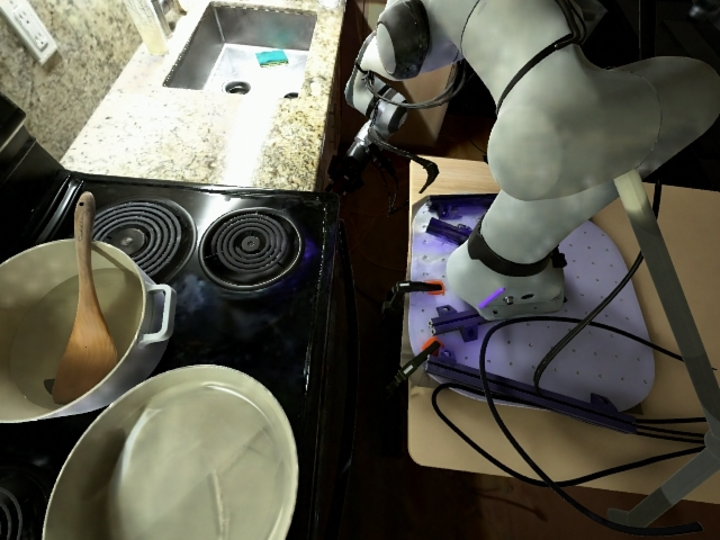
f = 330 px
Prompt: From this vantage point, how far off is the wooden spatula at pixel (89, 320)?
Response: about 48.9 centimeters

Prompt: What is the distance between the camera and the spot at pixel (178, 456)?
Response: about 45.0 centimeters

Prompt: Give me the range from the camera to the spot at pixel (700, 63).
Response: about 32.3 centimeters

Prompt: Estimate the camera's range to the spot at pixel (260, 286).
Response: about 59.1 centimeters

Prompt: between the spot at pixel (195, 151) and the spot at pixel (525, 17) which is further from camera
Response: the spot at pixel (195, 151)

Prompt: Work out how far the spot at pixel (231, 135) is from the camera's viewpoint.
Response: about 85.4 centimeters

Prompt: What distance separates the spot at pixel (525, 17) from the wooden spatula at pixel (89, 320)?
Response: about 68.8 centimeters

